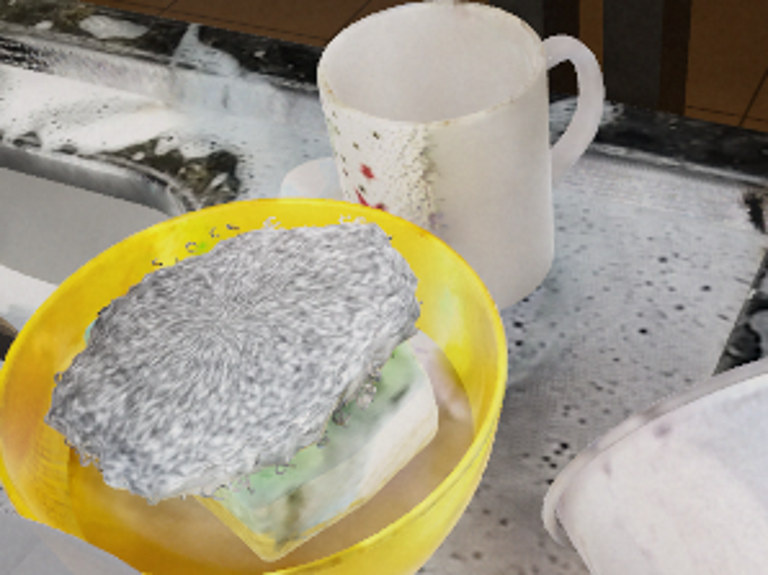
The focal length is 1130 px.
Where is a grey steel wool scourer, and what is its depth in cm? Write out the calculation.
Position in the image: (217, 349)
Endpoints: (79, 460), (399, 255)
Size in the image = sqrt((399 - 79)^2 + (460 - 255)^2) = 380 px
True size: about 9.7 cm
Distance from the camera = focal length * true size / size in the image = 1130 * 9.7 / 380 = 28.8 cm
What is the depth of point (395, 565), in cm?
27.7
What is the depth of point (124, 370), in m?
0.290
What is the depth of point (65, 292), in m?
0.336
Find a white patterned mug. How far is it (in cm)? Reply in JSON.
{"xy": [449, 148], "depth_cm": 36.5}
